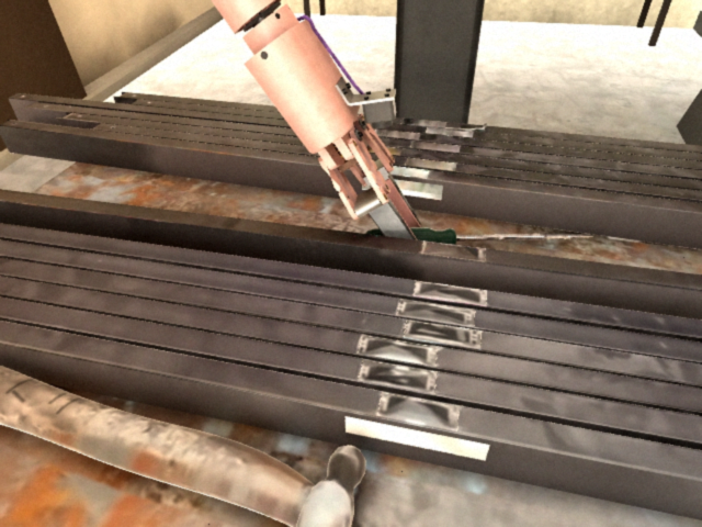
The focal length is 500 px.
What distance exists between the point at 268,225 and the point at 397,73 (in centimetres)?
56.6

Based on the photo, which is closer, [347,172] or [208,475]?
[208,475]

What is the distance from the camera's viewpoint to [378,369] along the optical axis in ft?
1.005

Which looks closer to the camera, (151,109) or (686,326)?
(686,326)

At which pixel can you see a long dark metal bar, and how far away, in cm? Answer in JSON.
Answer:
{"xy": [578, 163], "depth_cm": 50.4}

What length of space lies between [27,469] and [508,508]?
0.283 m

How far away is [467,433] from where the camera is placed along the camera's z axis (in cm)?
27.1

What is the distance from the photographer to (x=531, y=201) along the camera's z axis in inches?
18.38

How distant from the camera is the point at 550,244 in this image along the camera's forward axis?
463 millimetres

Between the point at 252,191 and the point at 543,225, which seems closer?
the point at 543,225

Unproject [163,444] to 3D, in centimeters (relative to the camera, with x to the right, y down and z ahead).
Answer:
(-10.5, 10.1, 28.0)

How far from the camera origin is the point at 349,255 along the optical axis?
16.01 inches

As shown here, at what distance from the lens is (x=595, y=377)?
0.299 m

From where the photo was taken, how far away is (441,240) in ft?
1.465

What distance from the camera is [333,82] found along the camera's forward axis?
38.2 cm

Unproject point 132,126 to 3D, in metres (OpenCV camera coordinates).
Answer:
(-0.261, -0.163, 0.594)

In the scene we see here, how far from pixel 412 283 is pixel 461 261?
4.7 centimetres

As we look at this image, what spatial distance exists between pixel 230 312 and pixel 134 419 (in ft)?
0.298
